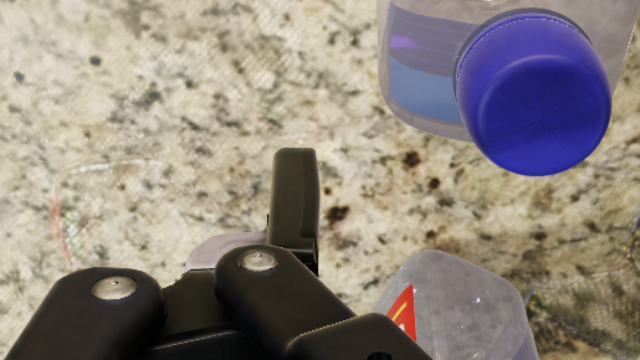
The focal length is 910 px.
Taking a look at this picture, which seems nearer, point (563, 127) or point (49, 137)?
point (563, 127)

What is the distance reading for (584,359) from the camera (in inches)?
16.94

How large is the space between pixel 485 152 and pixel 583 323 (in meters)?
0.262

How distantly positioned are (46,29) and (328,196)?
13.6 cm

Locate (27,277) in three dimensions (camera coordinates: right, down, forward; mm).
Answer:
(-134, 45, 425)

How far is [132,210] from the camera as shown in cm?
40.5

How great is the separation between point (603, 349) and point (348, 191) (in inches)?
5.68

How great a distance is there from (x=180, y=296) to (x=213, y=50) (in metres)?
0.255

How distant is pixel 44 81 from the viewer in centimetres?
37.9

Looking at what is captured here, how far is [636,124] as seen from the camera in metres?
0.374

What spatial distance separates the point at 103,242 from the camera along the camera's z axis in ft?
1.358

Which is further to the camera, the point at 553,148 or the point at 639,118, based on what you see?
the point at 639,118

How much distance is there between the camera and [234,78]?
1.227ft

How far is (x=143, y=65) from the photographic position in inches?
14.70

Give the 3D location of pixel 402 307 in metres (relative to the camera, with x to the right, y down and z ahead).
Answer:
(0.034, 0.052, 0.377)

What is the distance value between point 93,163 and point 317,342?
12.38 inches

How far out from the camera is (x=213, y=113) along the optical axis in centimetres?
38.2

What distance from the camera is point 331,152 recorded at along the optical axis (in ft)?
1.270

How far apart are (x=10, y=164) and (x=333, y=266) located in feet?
0.486

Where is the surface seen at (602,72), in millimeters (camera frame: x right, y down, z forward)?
(55, -21, 178)

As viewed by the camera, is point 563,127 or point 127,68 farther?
point 127,68
